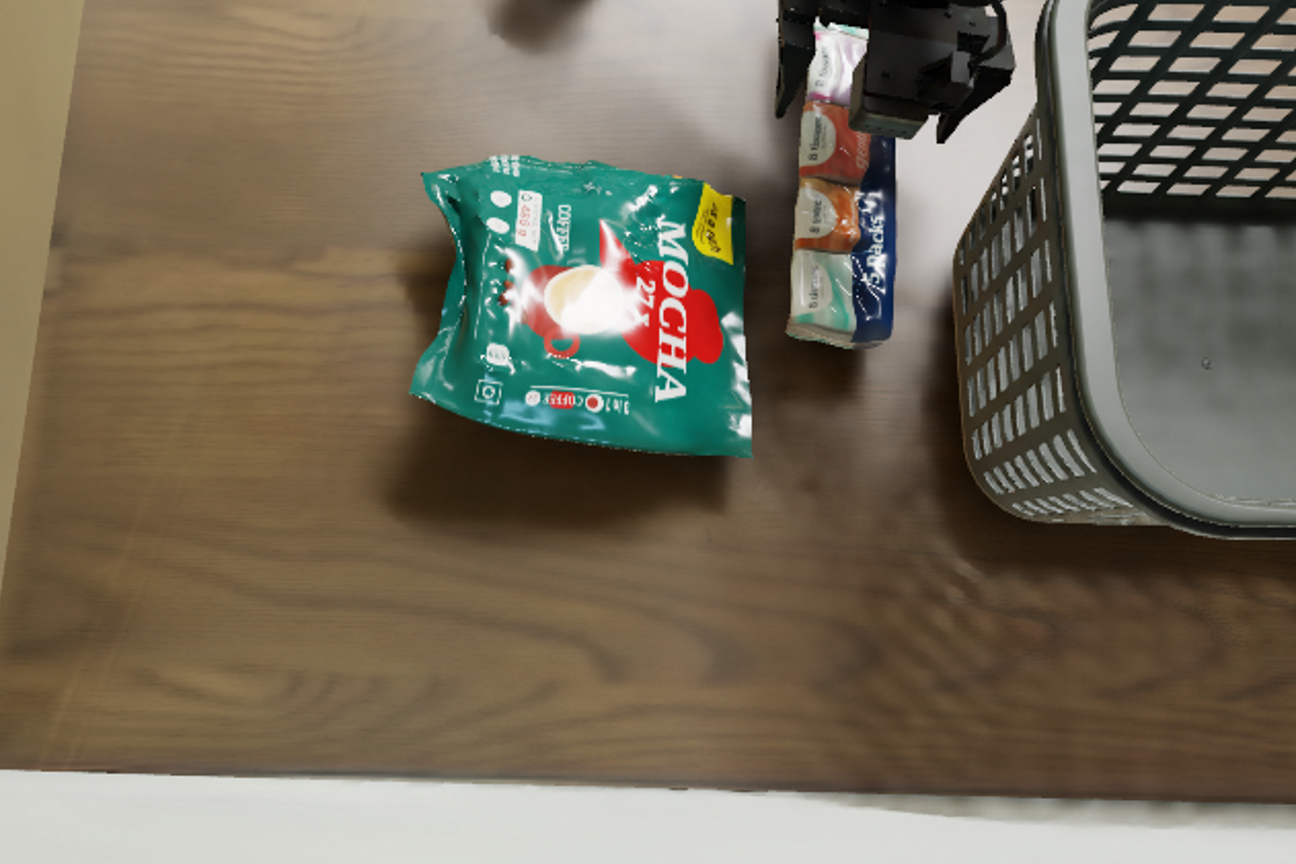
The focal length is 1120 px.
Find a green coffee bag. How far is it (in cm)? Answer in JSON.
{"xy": [563, 354], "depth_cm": 68.4}
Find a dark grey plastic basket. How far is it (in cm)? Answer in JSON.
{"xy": [1140, 335], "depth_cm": 77.7}
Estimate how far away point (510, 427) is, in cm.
67.6
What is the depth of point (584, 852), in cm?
44.9
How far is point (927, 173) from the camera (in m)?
0.821
